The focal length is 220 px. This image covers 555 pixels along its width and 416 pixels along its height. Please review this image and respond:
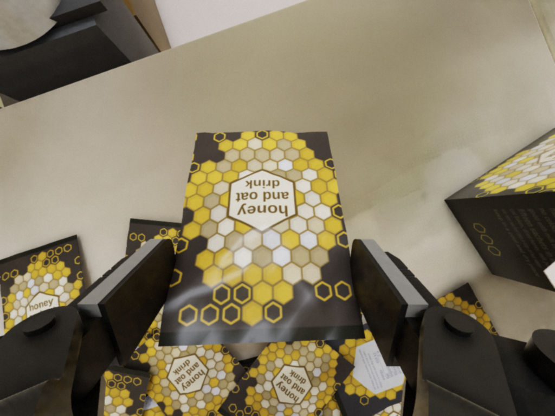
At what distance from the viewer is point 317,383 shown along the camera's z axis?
0.198 m

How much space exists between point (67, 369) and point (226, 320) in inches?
1.96

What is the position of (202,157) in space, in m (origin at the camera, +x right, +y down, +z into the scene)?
(-0.040, -0.027, 0.119)

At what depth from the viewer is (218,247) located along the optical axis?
0.095 m

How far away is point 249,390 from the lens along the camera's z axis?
0.198m

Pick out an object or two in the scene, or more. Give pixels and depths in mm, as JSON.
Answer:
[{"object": "packet", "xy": [256, 225], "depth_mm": 96}]

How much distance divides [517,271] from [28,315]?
0.422m

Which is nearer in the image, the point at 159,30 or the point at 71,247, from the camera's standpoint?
the point at 71,247

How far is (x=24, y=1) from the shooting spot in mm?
190

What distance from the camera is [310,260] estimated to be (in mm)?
94

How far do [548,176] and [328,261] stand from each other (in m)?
0.176

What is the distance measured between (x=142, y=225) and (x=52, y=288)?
93 millimetres

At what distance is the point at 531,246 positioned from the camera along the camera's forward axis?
0.164 metres

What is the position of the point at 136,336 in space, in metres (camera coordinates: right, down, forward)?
(-0.043, 0.039, 0.068)

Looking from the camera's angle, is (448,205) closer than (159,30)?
Yes

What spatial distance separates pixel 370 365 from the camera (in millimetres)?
201

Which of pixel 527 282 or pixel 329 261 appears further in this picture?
pixel 527 282

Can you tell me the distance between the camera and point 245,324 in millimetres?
84
